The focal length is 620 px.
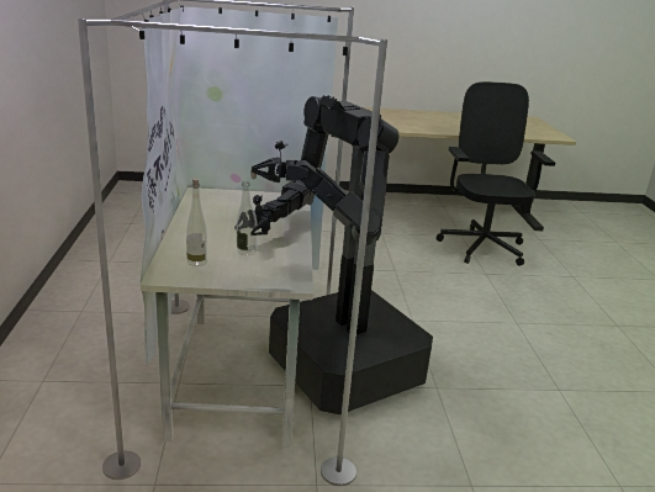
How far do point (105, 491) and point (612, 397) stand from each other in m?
2.289

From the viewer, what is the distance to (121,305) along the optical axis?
3.421m

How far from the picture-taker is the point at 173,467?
238.4cm

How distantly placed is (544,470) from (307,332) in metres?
1.145

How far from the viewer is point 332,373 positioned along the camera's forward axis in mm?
2604

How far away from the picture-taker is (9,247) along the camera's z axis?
309.1 centimetres

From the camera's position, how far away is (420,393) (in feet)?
9.528

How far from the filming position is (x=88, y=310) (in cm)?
335.2

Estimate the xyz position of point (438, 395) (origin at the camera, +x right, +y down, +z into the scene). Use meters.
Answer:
(0.516, 0.694, 2.906)

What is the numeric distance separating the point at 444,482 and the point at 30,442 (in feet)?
5.350

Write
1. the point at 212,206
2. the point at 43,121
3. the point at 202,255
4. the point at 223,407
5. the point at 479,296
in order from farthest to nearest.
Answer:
1. the point at 479,296
2. the point at 43,121
3. the point at 212,206
4. the point at 223,407
5. the point at 202,255

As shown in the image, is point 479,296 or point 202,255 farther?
point 479,296

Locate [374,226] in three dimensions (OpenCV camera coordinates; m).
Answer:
(0.162, -0.068, 2.158)

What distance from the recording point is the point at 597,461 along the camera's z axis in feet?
8.474

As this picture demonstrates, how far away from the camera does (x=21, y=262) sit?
10.665ft

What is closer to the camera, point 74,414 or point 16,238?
point 74,414

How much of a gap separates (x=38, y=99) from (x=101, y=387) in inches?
65.65
